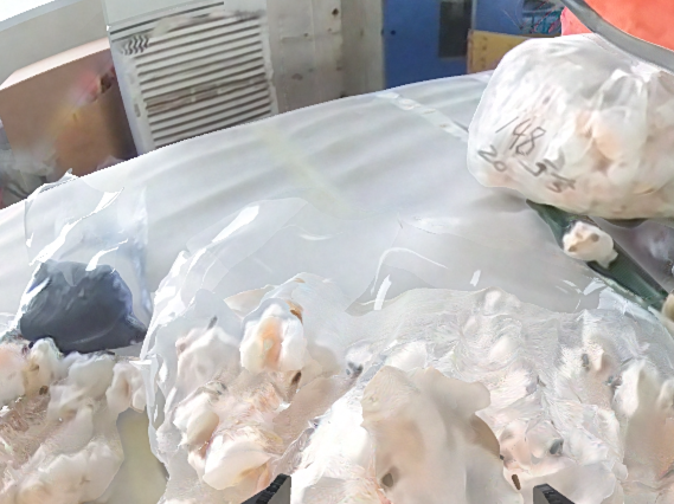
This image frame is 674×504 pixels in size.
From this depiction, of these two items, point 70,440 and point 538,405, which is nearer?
point 538,405

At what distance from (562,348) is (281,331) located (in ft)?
0.66

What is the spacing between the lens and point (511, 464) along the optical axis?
0.18 meters

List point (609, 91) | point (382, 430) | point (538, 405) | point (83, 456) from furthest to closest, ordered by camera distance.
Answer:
point (609, 91), point (83, 456), point (538, 405), point (382, 430)

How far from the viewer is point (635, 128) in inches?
15.37

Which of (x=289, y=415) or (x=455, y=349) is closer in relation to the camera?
(x=455, y=349)

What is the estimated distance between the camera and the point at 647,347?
294mm

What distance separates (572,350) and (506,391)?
10.1cm

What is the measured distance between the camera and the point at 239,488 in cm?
27.0

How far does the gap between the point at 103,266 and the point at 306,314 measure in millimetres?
287

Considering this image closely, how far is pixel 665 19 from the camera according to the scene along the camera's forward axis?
459mm

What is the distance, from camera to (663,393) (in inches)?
9.23

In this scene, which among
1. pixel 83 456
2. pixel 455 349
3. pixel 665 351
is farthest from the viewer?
pixel 83 456

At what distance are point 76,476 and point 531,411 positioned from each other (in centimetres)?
35.1

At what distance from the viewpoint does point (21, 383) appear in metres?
0.39

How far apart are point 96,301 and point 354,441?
37.2 centimetres

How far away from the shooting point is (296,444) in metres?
0.23

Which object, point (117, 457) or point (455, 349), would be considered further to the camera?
point (117, 457)

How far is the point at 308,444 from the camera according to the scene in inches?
9.89

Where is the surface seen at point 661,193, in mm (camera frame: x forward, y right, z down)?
(434, 355, -69)

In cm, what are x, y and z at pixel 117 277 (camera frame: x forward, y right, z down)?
(50.5, -25.1, 2.7)

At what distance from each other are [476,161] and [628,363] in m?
0.37

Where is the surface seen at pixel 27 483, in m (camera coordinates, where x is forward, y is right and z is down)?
(0.284, -0.247, 0.169)
